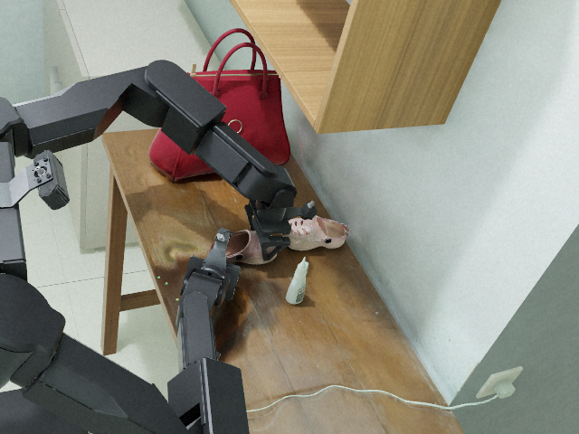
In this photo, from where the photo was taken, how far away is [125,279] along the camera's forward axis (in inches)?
98.61

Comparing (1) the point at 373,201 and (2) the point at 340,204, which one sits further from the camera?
(2) the point at 340,204

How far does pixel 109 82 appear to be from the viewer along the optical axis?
126.7 cm

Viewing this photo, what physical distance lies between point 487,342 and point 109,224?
1082 mm

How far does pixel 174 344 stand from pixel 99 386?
1459 millimetres

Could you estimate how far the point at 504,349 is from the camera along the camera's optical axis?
1.262 meters

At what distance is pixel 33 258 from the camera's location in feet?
8.150

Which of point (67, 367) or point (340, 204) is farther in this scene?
point (340, 204)

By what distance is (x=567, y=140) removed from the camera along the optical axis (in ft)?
3.332

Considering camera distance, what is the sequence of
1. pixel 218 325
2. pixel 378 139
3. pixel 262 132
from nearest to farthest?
pixel 218 325
pixel 378 139
pixel 262 132

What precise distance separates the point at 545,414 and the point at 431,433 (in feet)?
1.858

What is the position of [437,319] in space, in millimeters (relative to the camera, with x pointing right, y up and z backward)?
(298, -207, -1363)

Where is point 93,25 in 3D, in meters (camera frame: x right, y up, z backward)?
(-0.641, 0.626, -2.212)

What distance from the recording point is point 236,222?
156.3cm

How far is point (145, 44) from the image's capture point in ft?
7.210

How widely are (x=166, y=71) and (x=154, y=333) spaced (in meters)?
1.281

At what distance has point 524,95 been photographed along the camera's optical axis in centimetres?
108.3
